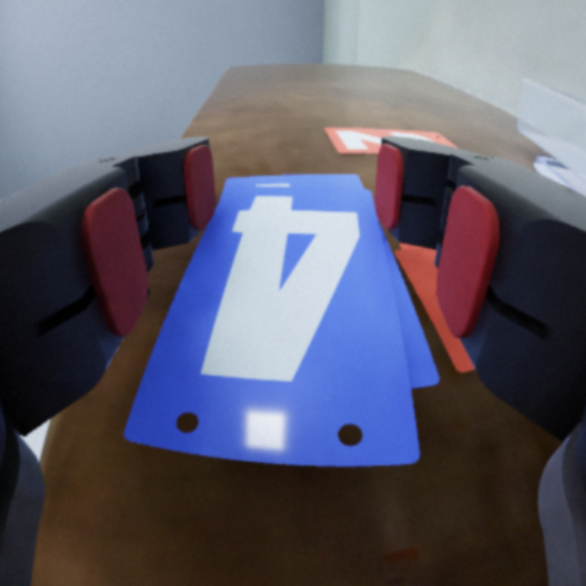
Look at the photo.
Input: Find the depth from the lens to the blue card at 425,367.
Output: 9.6cm.
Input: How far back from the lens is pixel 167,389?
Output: Around 9.1cm.
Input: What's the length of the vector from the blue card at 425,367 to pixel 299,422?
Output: About 4.2cm.
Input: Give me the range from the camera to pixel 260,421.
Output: The camera is 8.4cm from pixel 260,421.
